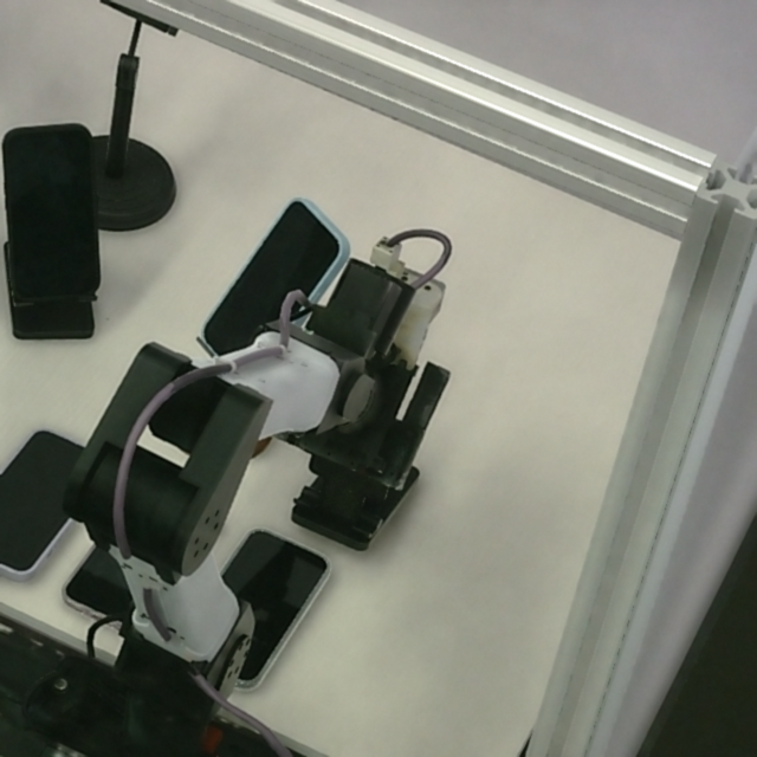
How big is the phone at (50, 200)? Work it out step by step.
Physical size: about 15.3 cm
Opposite edges: (46, 125), (57, 299)
Size in the image = sqrt((57 - 46)^2 + (299 - 125)^2) = 174 px
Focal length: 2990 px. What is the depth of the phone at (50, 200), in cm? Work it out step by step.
Depth = focal length * physical size / size in the image = 2990 * 15.3 / 174 = 262.9 cm
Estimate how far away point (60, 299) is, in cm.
256.2
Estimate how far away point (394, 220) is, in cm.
271.1
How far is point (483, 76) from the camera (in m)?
1.395
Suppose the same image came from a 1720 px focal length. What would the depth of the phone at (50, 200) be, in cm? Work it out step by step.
Depth = focal length * physical size / size in the image = 1720 * 15.3 / 174 = 151.2 cm
